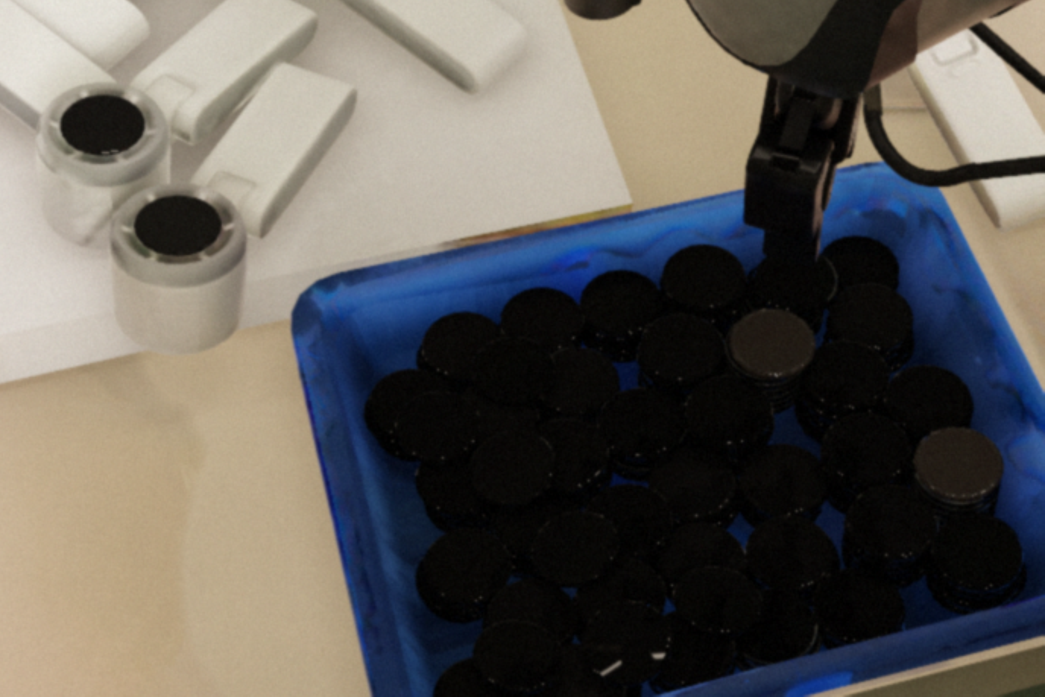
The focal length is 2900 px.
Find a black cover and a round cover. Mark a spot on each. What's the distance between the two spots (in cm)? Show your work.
Black cover: at (878, 324), depth ≈ 126.3 cm
Round cover: at (784, 354), depth ≈ 124.4 cm
Difference in the image plane ≈ 4.5 cm
Depth difference = 126.3 − 124.4 = 1.9 cm
Distance = √(difference in the image plane² + depth difference²) = √(4.5² + 1.9²) = 4.9 cm
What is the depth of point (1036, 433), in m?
1.205
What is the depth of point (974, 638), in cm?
114.8
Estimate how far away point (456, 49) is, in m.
1.331
